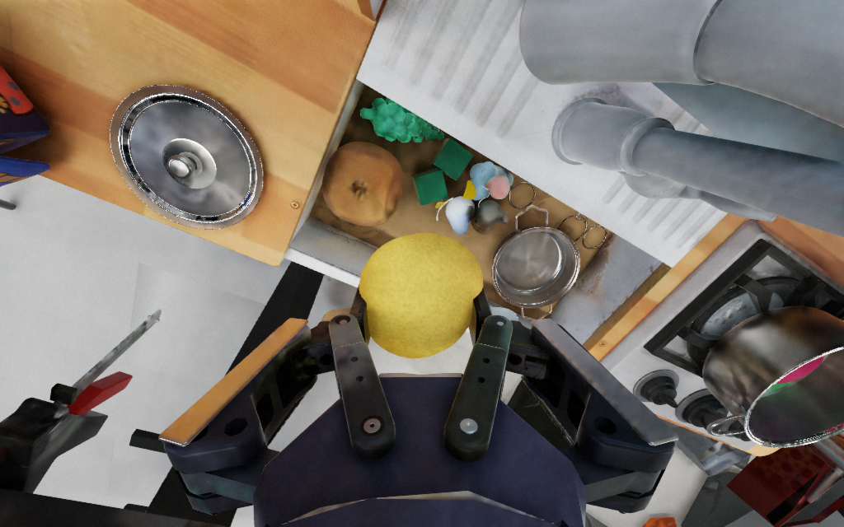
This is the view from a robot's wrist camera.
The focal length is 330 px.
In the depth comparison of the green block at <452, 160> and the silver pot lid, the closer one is the silver pot lid.
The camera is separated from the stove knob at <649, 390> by 0.358 m.
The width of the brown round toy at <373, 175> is 0.071 m.
